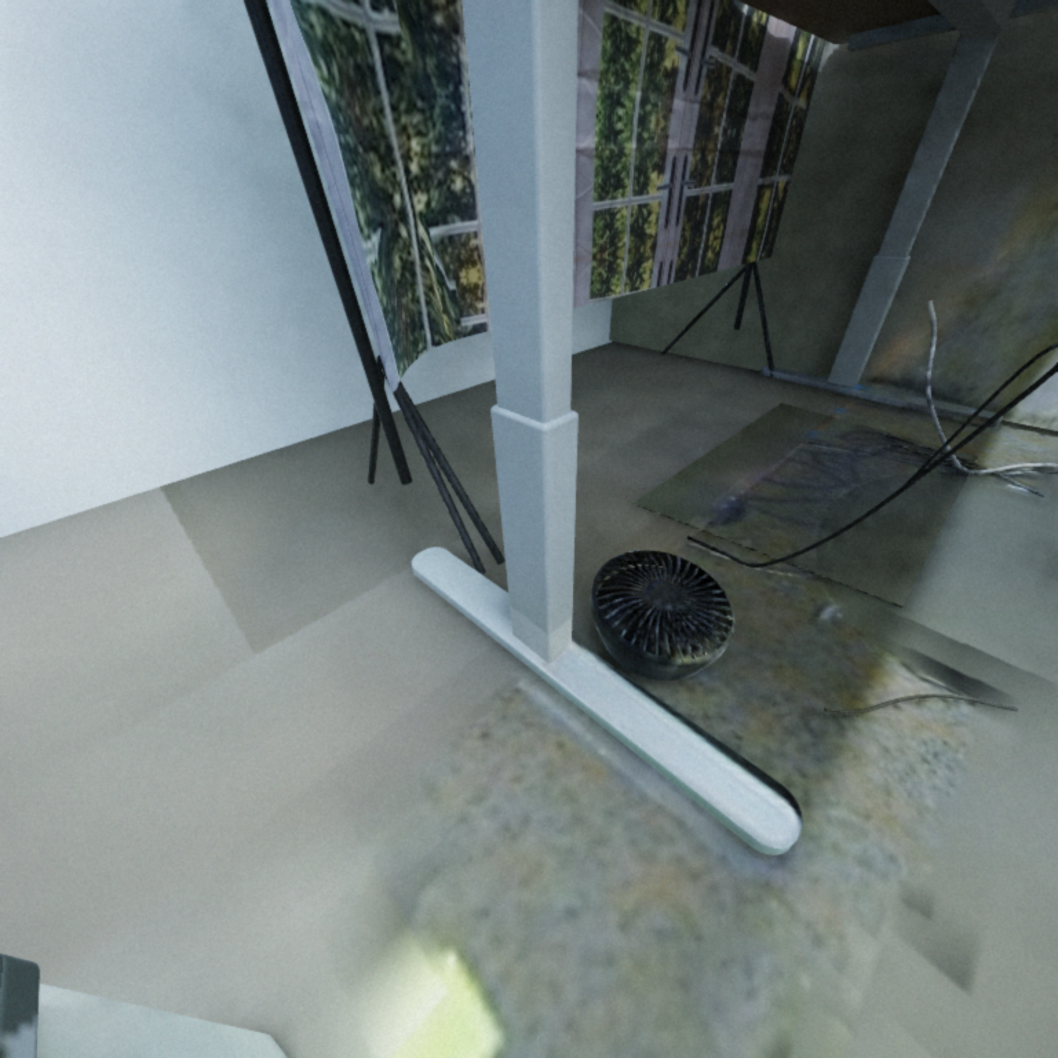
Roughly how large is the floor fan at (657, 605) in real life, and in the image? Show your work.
Physical span ≈ 21.0 cm
Edges: (631, 551), (692, 674)
Span in pixels = √((692 − 631)² + (674 − 551)²) = 137 px
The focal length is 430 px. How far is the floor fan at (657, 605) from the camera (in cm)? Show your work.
Depth = focal length × physical span / span in pixels = 430 × 21.0 / 137 = 65.9 cm
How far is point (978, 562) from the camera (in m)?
0.783
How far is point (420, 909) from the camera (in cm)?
42.9
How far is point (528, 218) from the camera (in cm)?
31.1
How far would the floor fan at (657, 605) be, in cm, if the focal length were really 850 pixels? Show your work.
Depth = focal length × physical span / span in pixels = 850 × 21.0 / 137 = 130.3 cm
